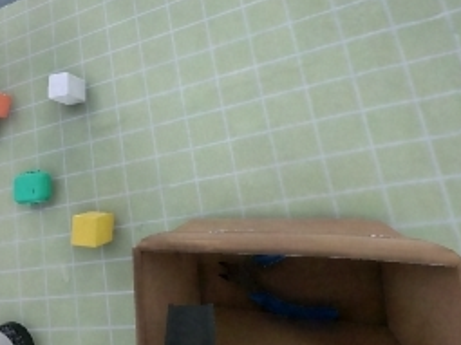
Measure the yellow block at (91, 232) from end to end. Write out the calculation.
Physical size ≈ 4.0 cm
Endpoints: (91, 247), (93, 211)
Apparent size = √((93 - 91)² + (247 - 211)²) = 36 px
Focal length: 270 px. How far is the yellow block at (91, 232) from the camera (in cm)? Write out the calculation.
Depth = focal length × physical size / apparent size = 270 × 4.0 / 36 = 30.0 cm
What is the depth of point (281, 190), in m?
0.295
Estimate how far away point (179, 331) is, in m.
0.155
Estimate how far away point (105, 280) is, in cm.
34.4
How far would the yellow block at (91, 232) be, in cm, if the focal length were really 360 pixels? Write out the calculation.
Depth = focal length × physical size / apparent size = 360 × 4.0 / 36 = 40.0 cm
